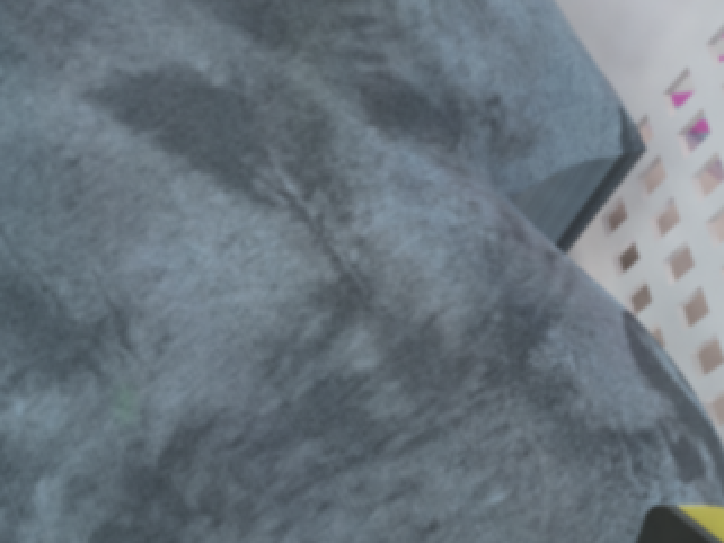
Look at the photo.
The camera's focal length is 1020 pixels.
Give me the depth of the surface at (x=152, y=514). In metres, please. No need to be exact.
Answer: 0.13m.
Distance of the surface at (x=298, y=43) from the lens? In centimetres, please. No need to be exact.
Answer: 17cm.
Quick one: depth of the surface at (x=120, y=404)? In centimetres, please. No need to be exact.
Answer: 14cm.
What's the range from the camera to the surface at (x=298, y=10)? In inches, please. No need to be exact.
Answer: 7in.
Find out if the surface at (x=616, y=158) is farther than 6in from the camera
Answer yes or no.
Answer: Yes.
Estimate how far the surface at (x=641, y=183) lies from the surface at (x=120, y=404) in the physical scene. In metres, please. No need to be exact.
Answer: 0.14m.
